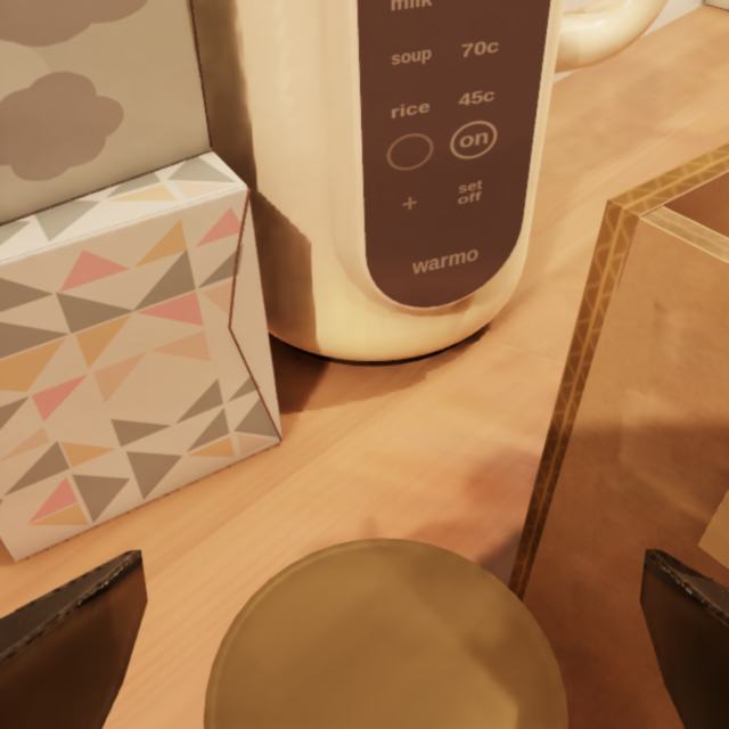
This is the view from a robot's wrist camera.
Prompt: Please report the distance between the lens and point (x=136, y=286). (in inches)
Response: Approx. 9.1 inches.

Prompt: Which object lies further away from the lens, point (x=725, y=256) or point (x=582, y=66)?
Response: Point (x=582, y=66).

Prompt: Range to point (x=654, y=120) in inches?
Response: Approx. 20.7 inches.

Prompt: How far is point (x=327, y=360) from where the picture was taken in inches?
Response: Approx. 13.8 inches.

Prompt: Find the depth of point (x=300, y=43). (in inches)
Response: Approx. 9.4 inches.

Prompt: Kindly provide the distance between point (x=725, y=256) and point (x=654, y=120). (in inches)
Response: Approx. 18.4 inches.

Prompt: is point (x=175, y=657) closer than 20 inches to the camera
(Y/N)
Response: Y.

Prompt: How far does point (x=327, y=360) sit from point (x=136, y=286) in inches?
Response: Approx. 5.2 inches.

